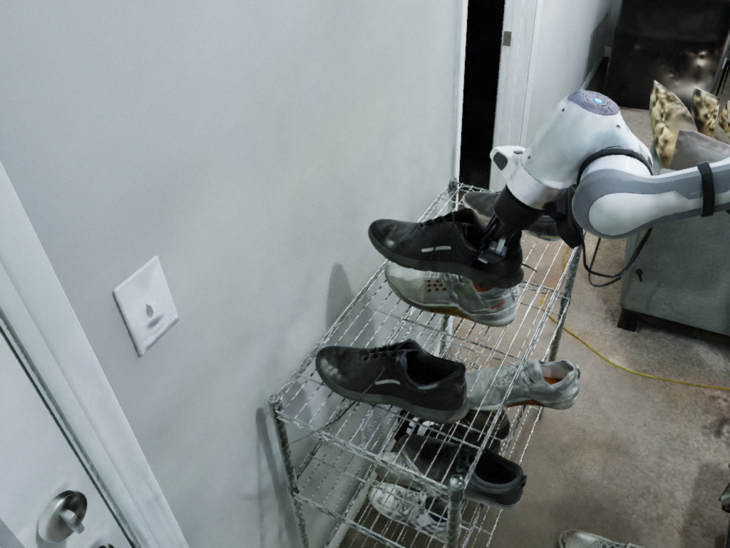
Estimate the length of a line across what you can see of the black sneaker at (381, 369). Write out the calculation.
Real size ~ 30.0 cm
Endpoints: (318, 352), (466, 392)
Size in pixels = sqrt((466 - 318)**2 + (392 - 352)**2) = 153 px
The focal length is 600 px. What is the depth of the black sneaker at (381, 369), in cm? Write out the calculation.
Distance = focal length * real size / size in pixels = 600 * 30.0 / 153 = 117.6 cm
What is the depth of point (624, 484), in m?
1.919
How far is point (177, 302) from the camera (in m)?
0.878
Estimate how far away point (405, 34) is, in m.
1.359
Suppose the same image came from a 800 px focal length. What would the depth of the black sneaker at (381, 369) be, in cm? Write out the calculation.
Distance = focal length * real size / size in pixels = 800 * 30.0 / 153 = 156.9 cm
